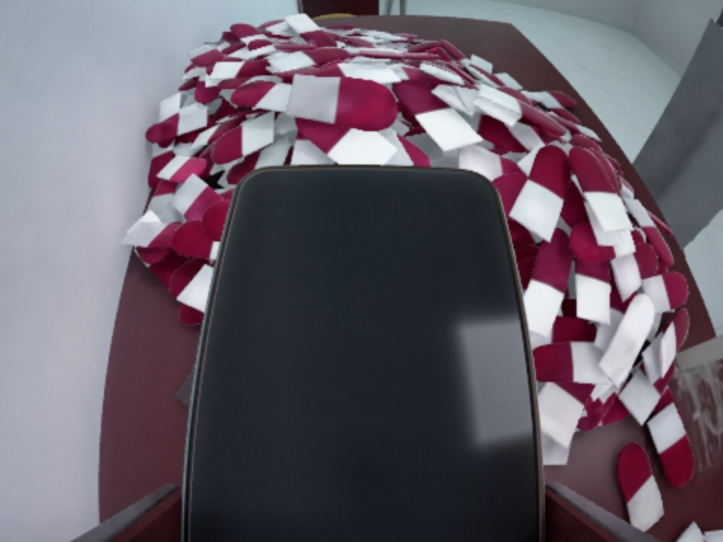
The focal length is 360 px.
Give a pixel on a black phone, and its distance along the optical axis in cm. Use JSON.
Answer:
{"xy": [319, 536], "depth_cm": 5.8}

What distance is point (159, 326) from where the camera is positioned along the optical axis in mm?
182

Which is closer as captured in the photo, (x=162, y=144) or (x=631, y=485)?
(x=631, y=485)

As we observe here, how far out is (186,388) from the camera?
0.161 m

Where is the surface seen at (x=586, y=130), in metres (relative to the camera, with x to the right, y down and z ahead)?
(0.195, -0.125, 0.258)

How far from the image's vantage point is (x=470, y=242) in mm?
92

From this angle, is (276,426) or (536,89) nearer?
(276,426)

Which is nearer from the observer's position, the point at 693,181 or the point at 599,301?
the point at 599,301

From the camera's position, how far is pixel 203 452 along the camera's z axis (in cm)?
6.6

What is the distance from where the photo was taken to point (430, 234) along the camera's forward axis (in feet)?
0.306

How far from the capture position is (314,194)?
0.100 metres

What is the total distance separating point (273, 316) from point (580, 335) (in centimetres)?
15.3

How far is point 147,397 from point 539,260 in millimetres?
209

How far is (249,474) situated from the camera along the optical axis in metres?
0.064

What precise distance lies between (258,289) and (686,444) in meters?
0.231

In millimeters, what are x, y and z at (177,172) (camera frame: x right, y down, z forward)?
(-125, -68, 220)

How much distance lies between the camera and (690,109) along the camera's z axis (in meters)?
0.349

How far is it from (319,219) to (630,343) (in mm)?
156
